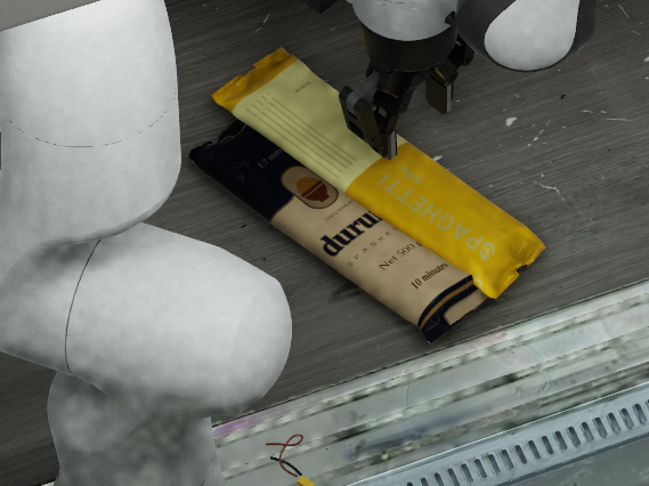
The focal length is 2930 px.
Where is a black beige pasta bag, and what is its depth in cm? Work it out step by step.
Location: (428, 292)
Endpoints: (316, 255), (356, 202)
Span in the image = sqrt((356 - 316)**2 + (255 - 202)**2) = 66 px
Actual span ~ 5.6 cm
Distance from the camera = focal length * actual span / span in the image = 2930 * 5.6 / 66 = 248.6 cm
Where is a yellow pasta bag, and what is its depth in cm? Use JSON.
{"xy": [332, 152], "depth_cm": 240.2}
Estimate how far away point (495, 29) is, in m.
2.085
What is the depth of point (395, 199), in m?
2.371
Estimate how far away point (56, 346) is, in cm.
189.0
